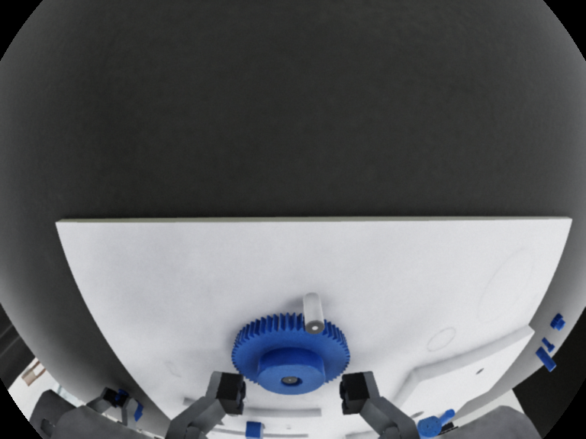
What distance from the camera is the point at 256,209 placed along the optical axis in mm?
92

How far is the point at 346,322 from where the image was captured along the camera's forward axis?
0.105 metres

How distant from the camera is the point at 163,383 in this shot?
0.439 feet

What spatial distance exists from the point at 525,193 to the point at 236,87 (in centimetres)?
16.8

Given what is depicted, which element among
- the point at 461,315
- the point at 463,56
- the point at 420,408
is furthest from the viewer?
the point at 420,408

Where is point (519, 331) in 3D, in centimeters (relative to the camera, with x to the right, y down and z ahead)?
(21.5, 10.7, 12.1)

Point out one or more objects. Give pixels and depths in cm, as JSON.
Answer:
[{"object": "big blue round gear", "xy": [268, 354], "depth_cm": 9.7}]

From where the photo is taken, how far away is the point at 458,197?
90 mm

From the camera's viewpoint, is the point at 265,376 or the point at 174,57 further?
the point at 265,376

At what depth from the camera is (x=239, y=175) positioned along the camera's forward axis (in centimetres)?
8.7

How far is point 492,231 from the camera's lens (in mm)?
90

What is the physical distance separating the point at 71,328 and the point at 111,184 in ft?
0.597

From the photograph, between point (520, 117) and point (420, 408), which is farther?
point (420, 408)

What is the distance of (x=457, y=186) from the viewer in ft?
0.290

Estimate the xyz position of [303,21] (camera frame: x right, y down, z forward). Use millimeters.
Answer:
(4, -77, 66)

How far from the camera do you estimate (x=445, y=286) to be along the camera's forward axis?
0.329ft

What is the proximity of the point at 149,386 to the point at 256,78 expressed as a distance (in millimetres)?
243

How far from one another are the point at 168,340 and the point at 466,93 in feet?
0.684
